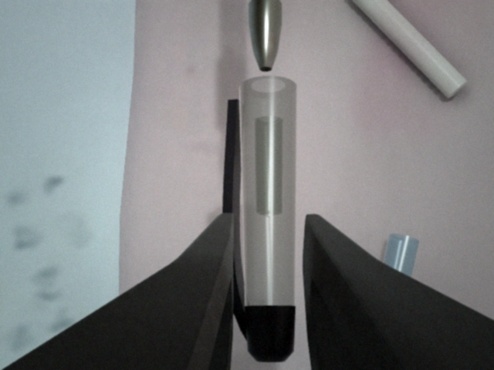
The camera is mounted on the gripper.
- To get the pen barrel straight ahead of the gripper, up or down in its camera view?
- up
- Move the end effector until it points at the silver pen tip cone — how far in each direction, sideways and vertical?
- left: 0.002 m and up: 0.040 m
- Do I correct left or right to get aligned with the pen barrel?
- right
